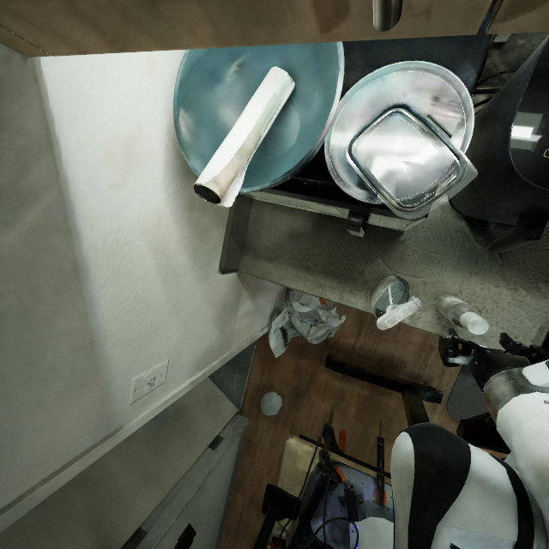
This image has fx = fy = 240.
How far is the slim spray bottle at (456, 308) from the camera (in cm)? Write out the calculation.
Real span ≈ 5.3 cm
Opposite edges: (447, 319), (463, 301)
Apparent span = sqrt((463 - 447)^2 + (319 - 301)^2) = 24 px
Distance from the camera = focal length * real span / apparent span = 240 * 5.3 / 24 = 53.0 cm
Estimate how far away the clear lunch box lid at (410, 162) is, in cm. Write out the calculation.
Real span ≈ 18.6 cm
Opposite edges: (370, 117), (445, 201)
Apparent span = sqrt((445 - 370)^2 + (201 - 117)^2) = 113 px
Distance from the camera = focal length * real span / apparent span = 240 * 18.6 / 113 = 39.5 cm
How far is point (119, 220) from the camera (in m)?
0.451
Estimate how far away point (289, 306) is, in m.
1.395
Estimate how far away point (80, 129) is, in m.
0.360
